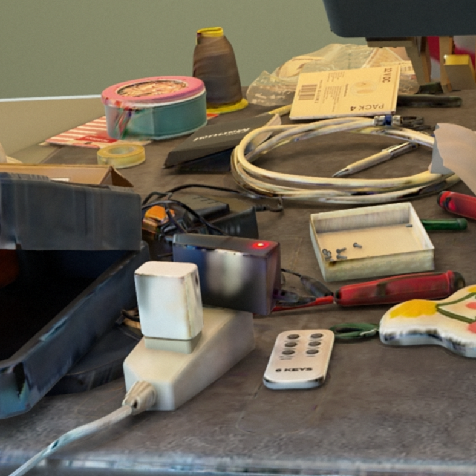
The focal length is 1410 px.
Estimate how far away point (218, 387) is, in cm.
87.2
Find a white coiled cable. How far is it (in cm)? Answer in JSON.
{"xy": [369, 190], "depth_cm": 118.7}
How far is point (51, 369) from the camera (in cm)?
85.8
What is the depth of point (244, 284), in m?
0.886
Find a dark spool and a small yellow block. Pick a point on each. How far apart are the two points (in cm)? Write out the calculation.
Dark spool: pixel (207, 51), depth ≈ 153.8 cm
Small yellow block: pixel (455, 64), depth ≈ 94.4 cm
Difference across the image ≈ 21.9 cm
Depth difference = 153.8 - 94.4 = 59.4 cm
Straight-line distance = √(difference across the image² + depth difference²) = √(21.9² + 59.4²) = 63.3 cm
